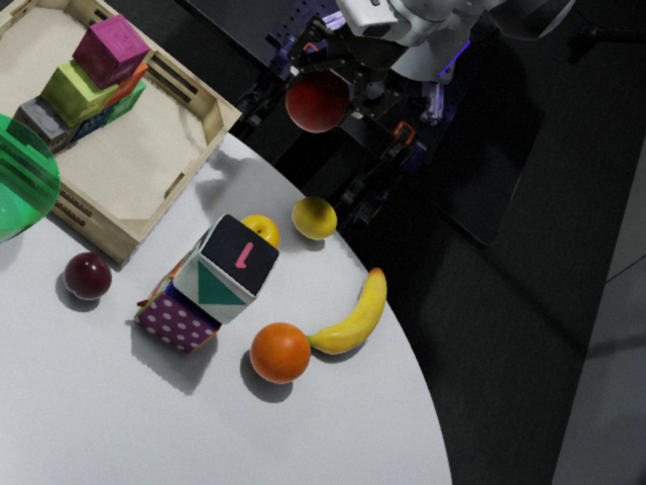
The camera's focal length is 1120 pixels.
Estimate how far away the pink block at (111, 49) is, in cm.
125.4
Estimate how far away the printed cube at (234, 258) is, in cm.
121.5
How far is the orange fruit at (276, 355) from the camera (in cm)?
131.0
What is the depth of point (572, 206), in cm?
316.4
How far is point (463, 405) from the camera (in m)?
2.54
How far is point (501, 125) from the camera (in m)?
1.84
